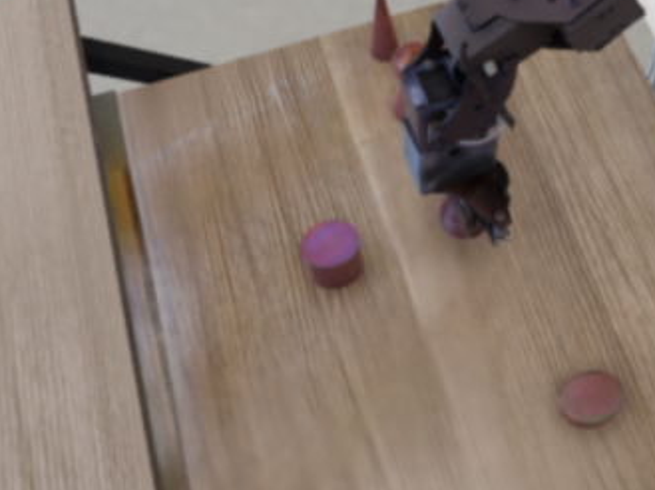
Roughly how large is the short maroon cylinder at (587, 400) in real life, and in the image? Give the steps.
True span ≈ 4.0 cm
Edge pixels: (559, 400), (622, 400)
Span in pixels = 622 - 559 = 63 px
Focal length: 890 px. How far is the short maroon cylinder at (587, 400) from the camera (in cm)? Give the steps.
Depth = focal length · true span / span in pixels = 890 · 4.0 / 63 = 56.5 cm
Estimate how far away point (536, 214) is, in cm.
65.4
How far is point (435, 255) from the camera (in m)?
0.64
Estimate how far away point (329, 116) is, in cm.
70.3
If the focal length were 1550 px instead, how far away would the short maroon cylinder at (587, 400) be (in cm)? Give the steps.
Depth = focal length · true span / span in pixels = 1550 · 4.0 / 63 = 98.4 cm
